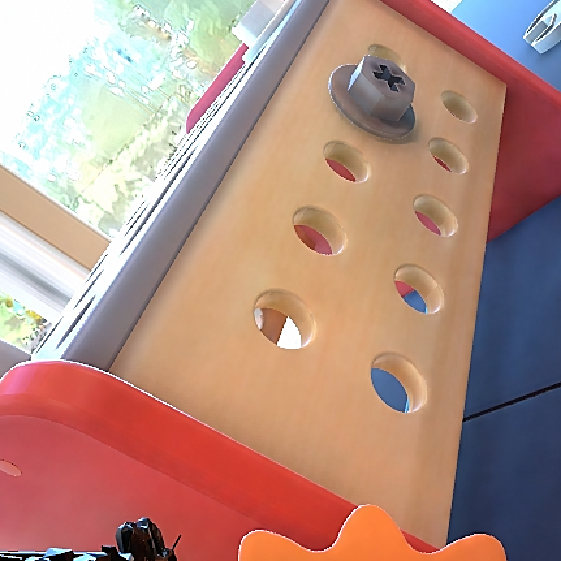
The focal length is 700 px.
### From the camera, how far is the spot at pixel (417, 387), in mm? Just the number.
183

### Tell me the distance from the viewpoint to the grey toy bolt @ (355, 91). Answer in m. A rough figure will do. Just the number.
0.23

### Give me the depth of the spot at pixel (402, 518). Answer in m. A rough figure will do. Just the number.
0.15

